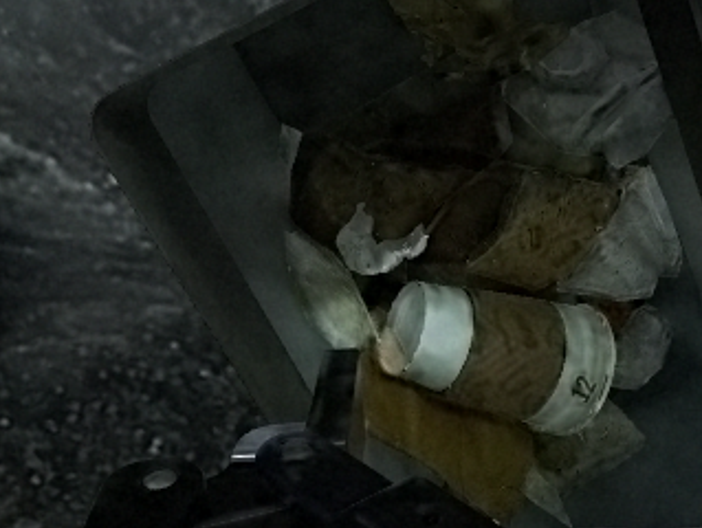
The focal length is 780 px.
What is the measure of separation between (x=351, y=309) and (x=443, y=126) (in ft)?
0.38

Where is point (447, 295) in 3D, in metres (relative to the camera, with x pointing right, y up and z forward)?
(0.058, -0.020, 0.449)

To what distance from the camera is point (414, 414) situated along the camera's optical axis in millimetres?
434

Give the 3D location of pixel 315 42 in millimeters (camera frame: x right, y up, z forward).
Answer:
(-19, 137, 509)

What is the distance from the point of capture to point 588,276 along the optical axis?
45.3cm

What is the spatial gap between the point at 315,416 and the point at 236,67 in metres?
0.40

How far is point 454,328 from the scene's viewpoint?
17.19 inches

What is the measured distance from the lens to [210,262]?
23.5 cm

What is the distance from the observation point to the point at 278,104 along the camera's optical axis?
1.710 ft

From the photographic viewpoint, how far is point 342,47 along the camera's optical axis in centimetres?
50.9

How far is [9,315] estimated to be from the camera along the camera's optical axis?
212 mm

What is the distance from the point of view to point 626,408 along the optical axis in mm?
574

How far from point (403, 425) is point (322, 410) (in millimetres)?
300

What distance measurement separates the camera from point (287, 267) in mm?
414

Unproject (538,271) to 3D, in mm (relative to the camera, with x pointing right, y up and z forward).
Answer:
(109, -6, 438)
